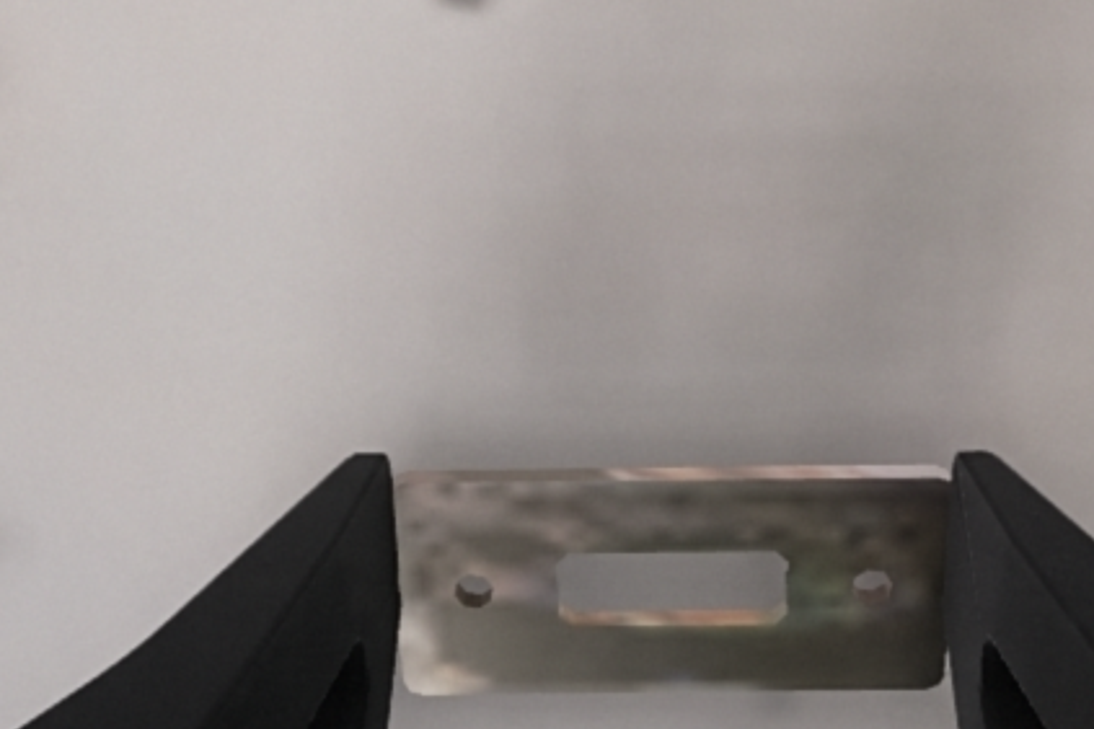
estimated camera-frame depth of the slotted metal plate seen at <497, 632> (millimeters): 115
